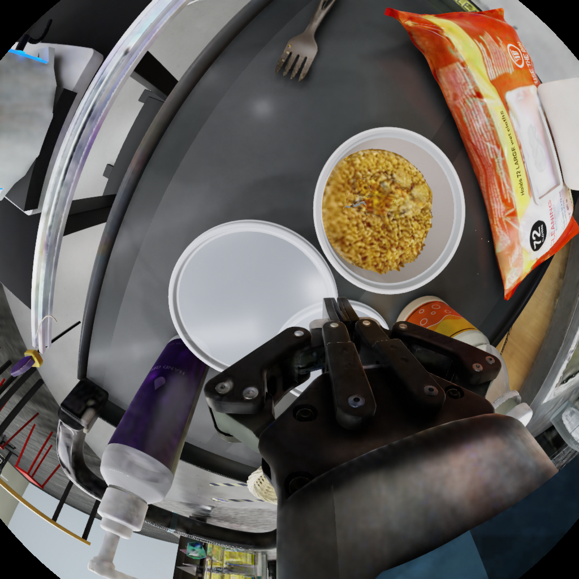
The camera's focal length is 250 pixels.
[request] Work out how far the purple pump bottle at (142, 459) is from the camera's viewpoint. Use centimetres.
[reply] Estimated at 10.2 cm.
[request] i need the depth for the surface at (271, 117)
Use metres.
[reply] 0.163 m.
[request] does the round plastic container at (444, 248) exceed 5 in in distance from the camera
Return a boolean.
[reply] True
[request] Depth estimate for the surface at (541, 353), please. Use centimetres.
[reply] It's roughly 28.0 cm from the lens.
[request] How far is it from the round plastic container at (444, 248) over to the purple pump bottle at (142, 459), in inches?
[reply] approx 9.7 in
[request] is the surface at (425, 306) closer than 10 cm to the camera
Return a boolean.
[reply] False
